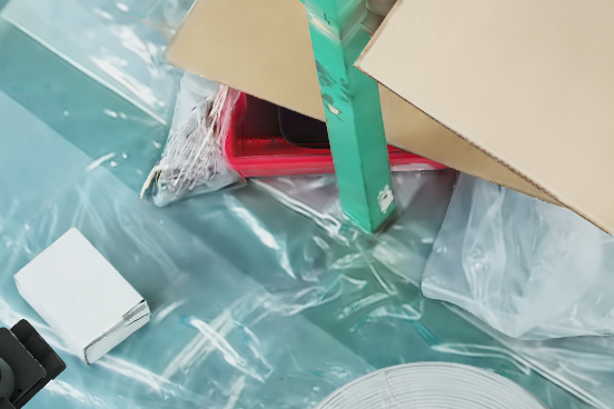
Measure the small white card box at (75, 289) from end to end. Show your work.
Physical span ≈ 12.4 cm
Opposite edges: (41, 253), (123, 340)
Span in pixels = sqrt((123 - 41)^2 + (340 - 253)^2) = 120 px
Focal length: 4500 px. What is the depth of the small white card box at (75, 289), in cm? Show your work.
Depth = focal length * physical span / span in pixels = 4500 * 12.4 / 120 = 465.0 cm
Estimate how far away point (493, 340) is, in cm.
462.0
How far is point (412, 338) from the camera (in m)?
4.630
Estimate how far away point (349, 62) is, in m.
4.229
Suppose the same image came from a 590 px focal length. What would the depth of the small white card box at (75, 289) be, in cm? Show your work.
Depth = focal length * physical span / span in pixels = 590 * 12.4 / 120 = 61.0 cm
